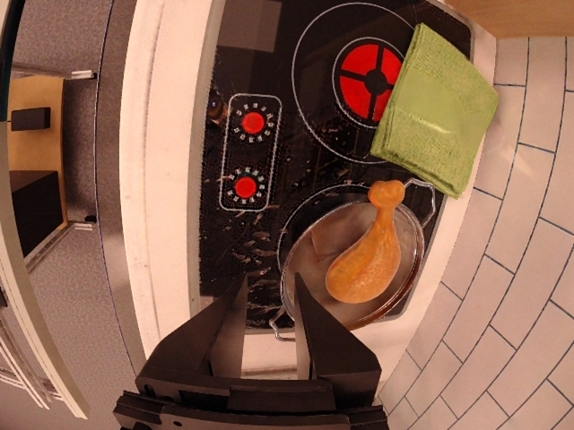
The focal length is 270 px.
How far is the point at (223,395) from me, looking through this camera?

2.5 in

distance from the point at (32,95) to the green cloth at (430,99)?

35.6 in

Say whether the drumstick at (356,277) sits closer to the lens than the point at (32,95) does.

yes

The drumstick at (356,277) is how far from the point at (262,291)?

2.7 in

